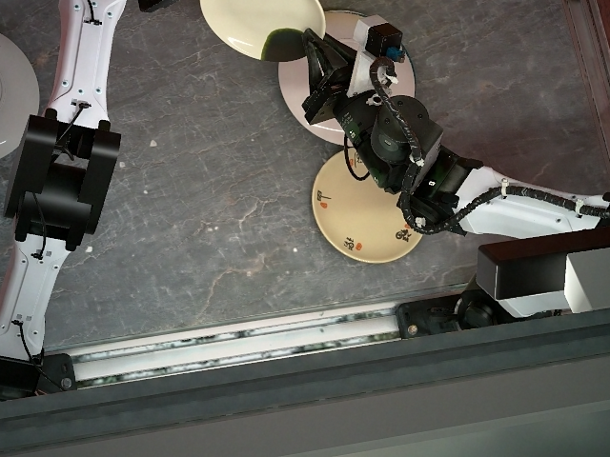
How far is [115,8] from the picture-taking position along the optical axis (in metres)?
1.854

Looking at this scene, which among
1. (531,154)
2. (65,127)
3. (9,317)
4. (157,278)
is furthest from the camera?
(531,154)

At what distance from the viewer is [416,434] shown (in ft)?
4.275

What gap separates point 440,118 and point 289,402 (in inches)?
47.61

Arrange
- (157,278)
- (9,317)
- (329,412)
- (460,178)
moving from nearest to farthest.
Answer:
(329,412) → (9,317) → (460,178) → (157,278)

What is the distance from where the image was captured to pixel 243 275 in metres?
2.253

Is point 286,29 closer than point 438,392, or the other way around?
point 438,392

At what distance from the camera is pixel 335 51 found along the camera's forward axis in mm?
2123

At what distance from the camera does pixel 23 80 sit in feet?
7.245

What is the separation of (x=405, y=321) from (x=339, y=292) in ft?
0.288

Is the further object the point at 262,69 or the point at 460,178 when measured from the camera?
the point at 262,69

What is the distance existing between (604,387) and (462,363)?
0.445 feet

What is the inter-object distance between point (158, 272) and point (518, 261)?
95.7 cm

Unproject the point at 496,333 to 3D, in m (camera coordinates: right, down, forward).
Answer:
(0.131, 0.072, 1.281)

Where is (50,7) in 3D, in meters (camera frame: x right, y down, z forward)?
(-0.311, -0.271, 2.284)

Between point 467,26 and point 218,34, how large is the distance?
0.406m

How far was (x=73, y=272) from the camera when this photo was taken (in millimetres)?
2193

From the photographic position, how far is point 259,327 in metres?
2.239

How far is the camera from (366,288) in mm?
2294

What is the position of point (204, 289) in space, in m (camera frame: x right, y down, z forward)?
(-0.120, 0.074, 2.233)

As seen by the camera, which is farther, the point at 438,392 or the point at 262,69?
the point at 262,69

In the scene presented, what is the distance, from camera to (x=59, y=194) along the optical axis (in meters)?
1.808

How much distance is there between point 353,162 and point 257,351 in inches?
10.89
